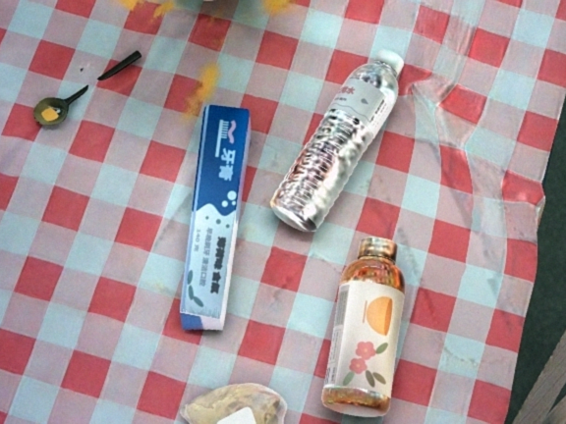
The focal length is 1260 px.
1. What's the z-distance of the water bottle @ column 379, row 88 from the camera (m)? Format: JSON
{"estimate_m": 1.30}
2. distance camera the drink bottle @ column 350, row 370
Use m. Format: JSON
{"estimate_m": 1.19}
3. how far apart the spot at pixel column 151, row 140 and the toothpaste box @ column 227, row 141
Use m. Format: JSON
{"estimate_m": 0.10}
